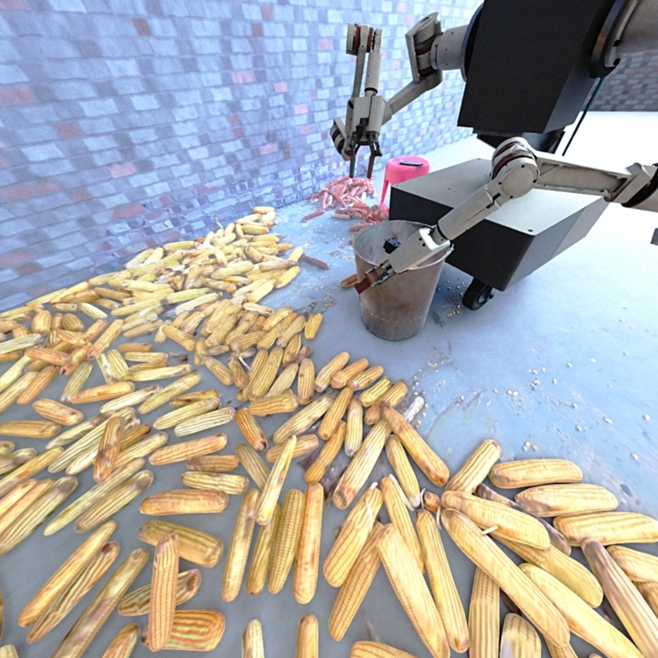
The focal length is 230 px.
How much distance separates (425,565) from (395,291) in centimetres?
61.3

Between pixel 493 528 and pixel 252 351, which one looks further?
pixel 252 351

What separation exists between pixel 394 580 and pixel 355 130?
1.073 m

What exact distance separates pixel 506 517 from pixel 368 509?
27.7cm

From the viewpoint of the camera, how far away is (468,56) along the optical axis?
584 millimetres

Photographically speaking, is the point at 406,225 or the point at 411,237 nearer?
the point at 411,237

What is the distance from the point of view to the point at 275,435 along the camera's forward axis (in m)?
0.673

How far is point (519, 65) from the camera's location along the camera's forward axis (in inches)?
19.60

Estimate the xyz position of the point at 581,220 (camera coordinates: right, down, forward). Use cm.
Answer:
(82.7, -36.3, 67.1)

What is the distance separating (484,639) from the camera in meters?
0.417

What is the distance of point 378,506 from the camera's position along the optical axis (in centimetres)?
55.0

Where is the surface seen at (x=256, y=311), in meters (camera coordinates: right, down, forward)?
(-0.315, -0.095, 1.026)

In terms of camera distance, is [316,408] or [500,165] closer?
[500,165]

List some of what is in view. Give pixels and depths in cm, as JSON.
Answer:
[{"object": "long ear", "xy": [417, 449], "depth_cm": 59.4}, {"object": "slender ear", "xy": [596, 527], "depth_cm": 47.2}, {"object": "yellow ear", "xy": [538, 600], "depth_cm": 40.0}, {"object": "orange ear", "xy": [326, 424], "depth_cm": 67.9}]

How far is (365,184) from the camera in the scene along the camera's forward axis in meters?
1.848

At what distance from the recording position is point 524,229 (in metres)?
0.563

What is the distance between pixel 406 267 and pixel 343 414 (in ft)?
1.584

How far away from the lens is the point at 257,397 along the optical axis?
0.762m
